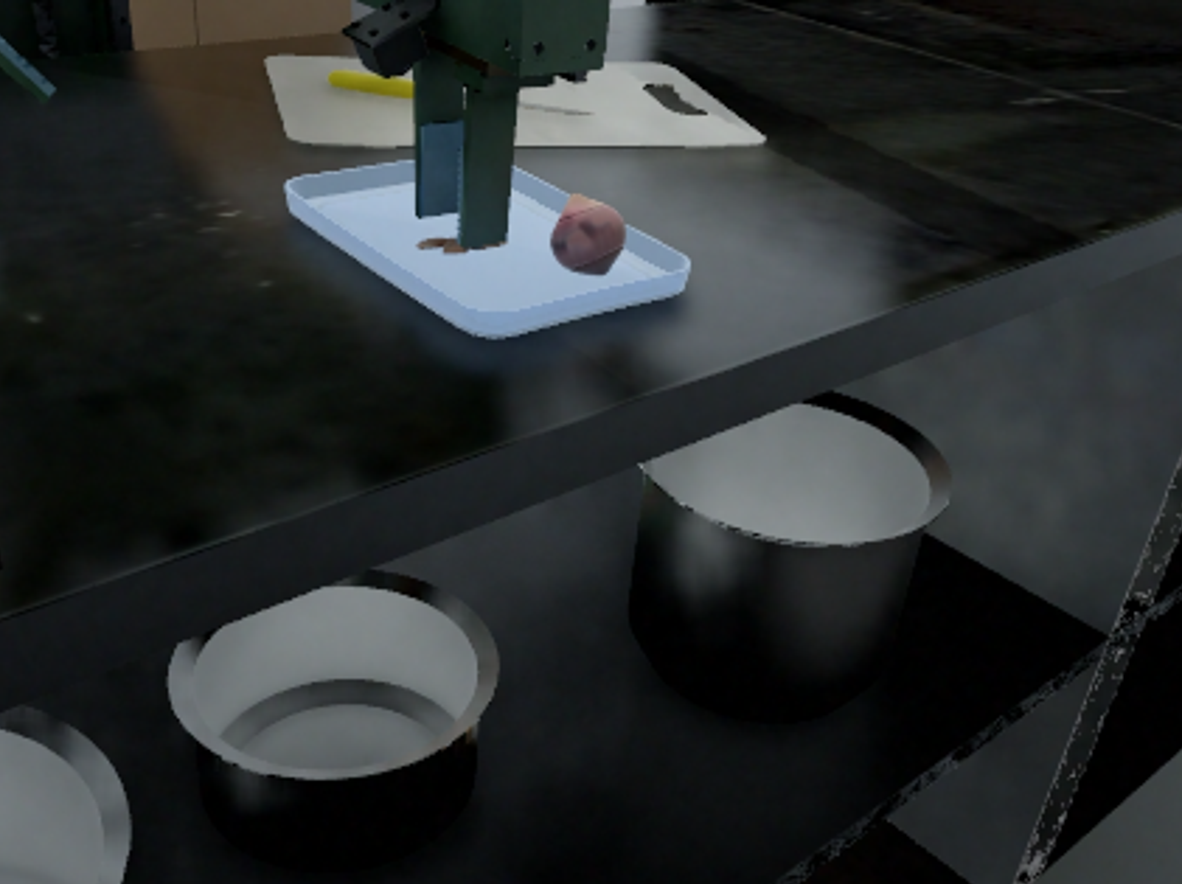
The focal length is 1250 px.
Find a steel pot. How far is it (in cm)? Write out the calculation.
Pixel: (807, 593)
Edge pixels: (640, 500), (903, 600)
Size in pixels = √((903 - 640)² + (600 - 500)²) = 281 px
Physical size ≈ 21.3 cm
Depth = focal length × physical size / size in pixels = 1250 × 21.3 / 281 = 94.8 cm
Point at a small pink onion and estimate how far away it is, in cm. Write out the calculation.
Pixel: (602, 239)
Edge pixels: (572, 272), (605, 205)
Size in pixels = √((605 - 572)² + (272 - 205)²) = 75 px
Physical size ≈ 3.4 cm
Depth = focal length × physical size / size in pixels = 1250 × 3.4 / 75 = 56.7 cm
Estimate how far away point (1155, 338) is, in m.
1.00
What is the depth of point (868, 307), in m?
0.61
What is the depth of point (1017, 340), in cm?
109.8
